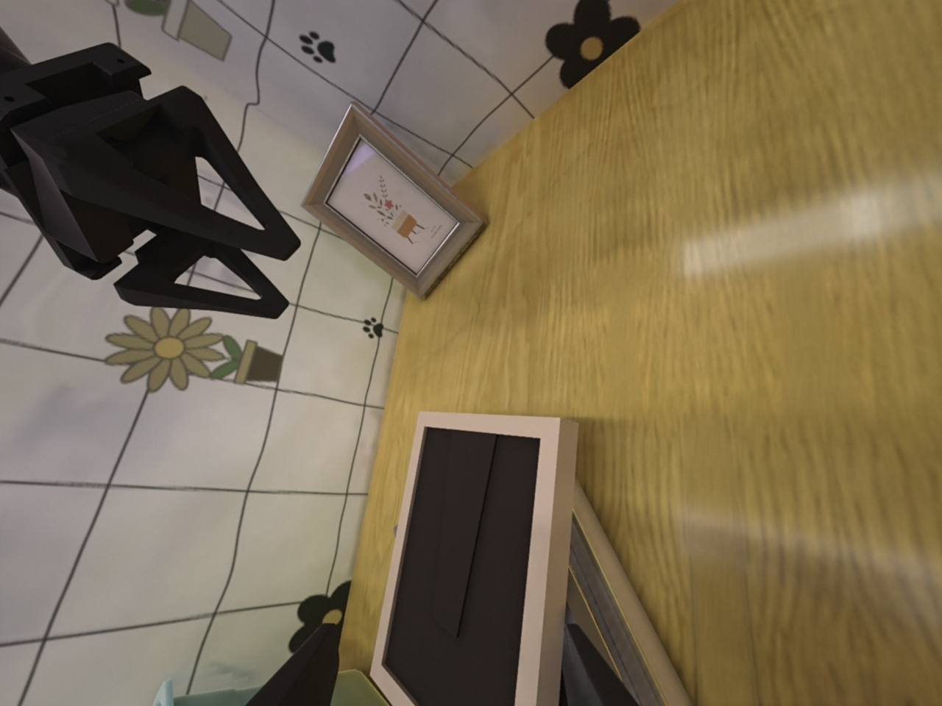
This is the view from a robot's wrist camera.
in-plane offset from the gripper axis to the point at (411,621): 3.6 centimeters to the left and 14.2 centimeters down.
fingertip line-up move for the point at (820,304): 18.8 centimeters to the right and 7.5 centimeters up.
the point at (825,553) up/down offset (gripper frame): 3.3 centimeters down.
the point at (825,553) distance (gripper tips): 18.0 centimeters.
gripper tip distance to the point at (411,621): 19.3 centimeters.
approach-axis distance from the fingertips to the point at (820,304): 11.5 centimeters.
